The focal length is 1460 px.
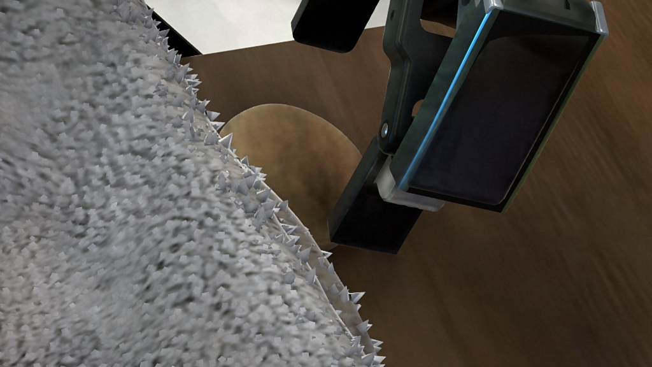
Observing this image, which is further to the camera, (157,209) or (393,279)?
(393,279)

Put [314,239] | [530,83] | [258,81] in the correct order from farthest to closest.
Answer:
[258,81] > [314,239] > [530,83]

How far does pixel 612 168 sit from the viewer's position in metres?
0.493

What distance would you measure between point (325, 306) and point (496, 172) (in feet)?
0.401

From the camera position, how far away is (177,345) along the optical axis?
244mm

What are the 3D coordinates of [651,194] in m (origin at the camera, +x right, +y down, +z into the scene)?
(0.108, 0.004, 0.484)

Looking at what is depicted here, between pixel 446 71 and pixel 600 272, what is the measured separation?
13.5 centimetres

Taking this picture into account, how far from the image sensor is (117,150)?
0.278 meters

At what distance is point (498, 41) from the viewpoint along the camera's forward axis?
13.36 inches

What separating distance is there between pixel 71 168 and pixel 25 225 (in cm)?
1.5

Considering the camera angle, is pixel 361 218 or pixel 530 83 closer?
pixel 530 83

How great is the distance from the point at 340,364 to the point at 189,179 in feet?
0.158

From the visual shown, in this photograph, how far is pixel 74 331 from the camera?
251 millimetres

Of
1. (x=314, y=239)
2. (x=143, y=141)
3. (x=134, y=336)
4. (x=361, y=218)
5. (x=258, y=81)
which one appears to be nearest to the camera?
(x=134, y=336)

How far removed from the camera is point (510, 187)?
14.51 inches

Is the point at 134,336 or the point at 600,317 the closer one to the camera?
the point at 134,336

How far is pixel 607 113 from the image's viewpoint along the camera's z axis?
0.514 m

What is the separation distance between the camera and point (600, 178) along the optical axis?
1.607ft

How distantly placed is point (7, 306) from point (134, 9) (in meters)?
0.078

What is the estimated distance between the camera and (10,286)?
0.849ft

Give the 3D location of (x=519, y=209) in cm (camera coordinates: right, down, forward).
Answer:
(6.4, 0.8, 47.8)

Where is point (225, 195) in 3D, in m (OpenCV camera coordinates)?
(-0.018, 0.002, 0.263)
